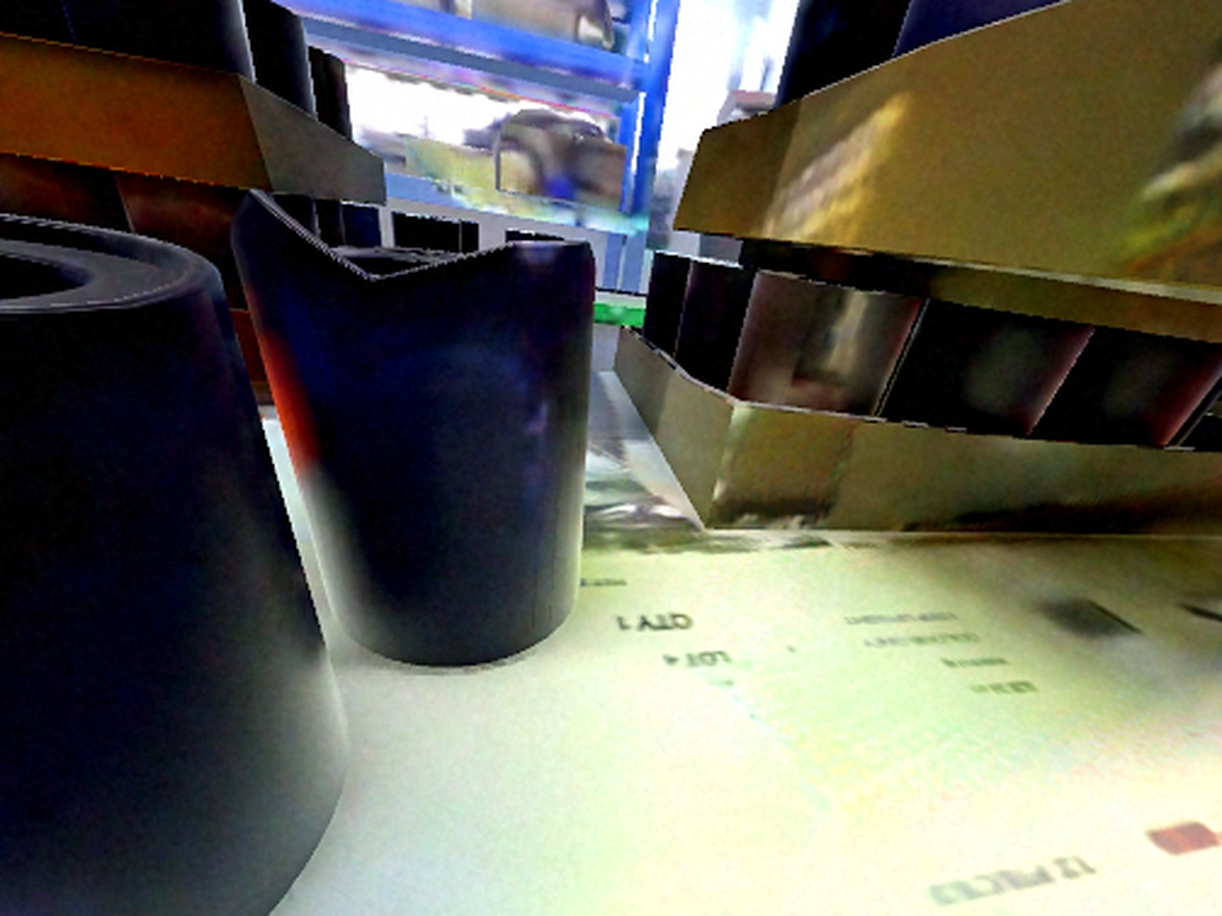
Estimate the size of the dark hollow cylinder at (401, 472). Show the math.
True size ≈ 13.4 cm
Opposite edges: (391, 660), (414, 248)
Size in the image = √((414 − 391)² + (660 − 248)²) = 413 px
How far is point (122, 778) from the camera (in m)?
0.062
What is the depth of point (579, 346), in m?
0.128
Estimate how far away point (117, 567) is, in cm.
5.5
